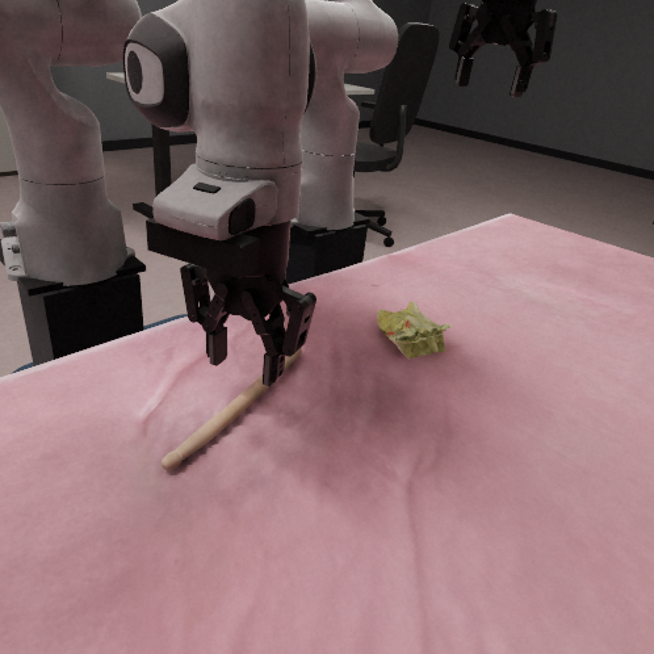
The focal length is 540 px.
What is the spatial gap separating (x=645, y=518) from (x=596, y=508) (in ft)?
0.139

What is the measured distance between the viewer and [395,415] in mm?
587

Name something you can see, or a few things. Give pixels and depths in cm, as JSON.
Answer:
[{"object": "wooden stick", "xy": [212, 428], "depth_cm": 51.9}, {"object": "crumpled green wrapper", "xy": [406, 327], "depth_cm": 70.3}]

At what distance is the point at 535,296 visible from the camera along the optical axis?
89.9 cm

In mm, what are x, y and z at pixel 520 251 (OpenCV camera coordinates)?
(383, -149, 1080)

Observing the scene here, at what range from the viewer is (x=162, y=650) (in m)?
0.350

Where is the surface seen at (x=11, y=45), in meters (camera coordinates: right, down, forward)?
(-0.355, -0.317, 0.604)

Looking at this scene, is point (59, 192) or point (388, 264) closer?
point (59, 192)

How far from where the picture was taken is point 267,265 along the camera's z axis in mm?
464

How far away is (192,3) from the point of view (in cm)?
39.0

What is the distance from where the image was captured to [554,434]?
23.13 inches

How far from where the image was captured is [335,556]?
16.77 inches

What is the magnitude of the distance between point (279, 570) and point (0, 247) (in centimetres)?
71.0

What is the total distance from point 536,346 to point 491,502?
0.323m

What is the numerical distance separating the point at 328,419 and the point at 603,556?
0.271 meters

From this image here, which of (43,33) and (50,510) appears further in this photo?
(43,33)

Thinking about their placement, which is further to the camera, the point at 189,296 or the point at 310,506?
the point at 189,296

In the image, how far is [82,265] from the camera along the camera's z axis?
0.764 metres
